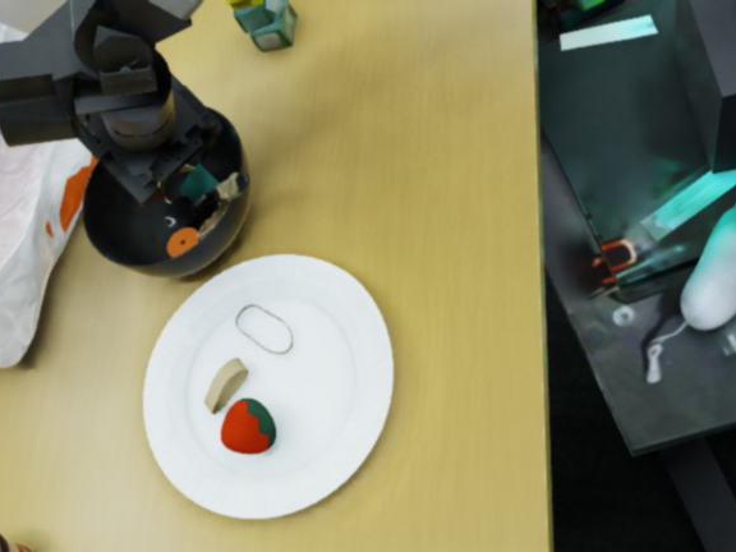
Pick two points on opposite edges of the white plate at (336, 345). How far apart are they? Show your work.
True span ≈ 22.5 cm
Edges: (268, 255), (268, 517)
Span in pixels = 517 - 255 = 262 px
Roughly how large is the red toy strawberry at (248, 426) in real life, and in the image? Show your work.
True span ≈ 4.4 cm
Edges: (248, 397), (248, 454)
Span in pixels = 454 - 397 = 57 px
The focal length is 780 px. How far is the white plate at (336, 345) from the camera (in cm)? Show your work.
Depth = focal length × true span / span in pixels = 780 × 22.5 / 262 = 67.0 cm
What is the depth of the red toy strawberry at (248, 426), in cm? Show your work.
Depth = focal length × true span / span in pixels = 780 × 4.4 / 57 = 60.2 cm
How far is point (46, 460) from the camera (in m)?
0.72
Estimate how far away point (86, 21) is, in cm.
46.3
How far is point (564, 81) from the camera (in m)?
0.79
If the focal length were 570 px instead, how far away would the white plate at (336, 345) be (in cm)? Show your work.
Depth = focal length × true span / span in pixels = 570 × 22.5 / 262 = 49.0 cm
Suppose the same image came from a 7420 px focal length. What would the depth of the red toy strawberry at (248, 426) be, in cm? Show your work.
Depth = focal length × true span / span in pixels = 7420 × 4.4 / 57 = 572.8 cm
